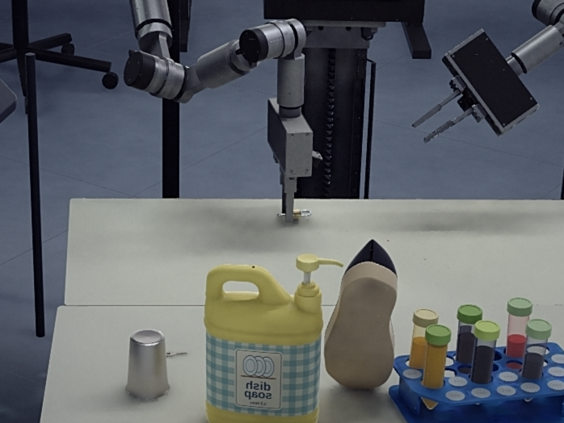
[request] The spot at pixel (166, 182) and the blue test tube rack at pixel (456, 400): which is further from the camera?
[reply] The spot at pixel (166, 182)
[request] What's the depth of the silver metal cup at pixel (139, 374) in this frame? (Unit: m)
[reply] About 2.09 metres
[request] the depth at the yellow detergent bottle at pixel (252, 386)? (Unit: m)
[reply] About 1.98 metres
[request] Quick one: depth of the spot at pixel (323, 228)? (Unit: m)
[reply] About 2.62 metres
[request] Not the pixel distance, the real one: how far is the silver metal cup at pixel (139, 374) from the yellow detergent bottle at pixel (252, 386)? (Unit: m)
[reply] About 0.19 metres
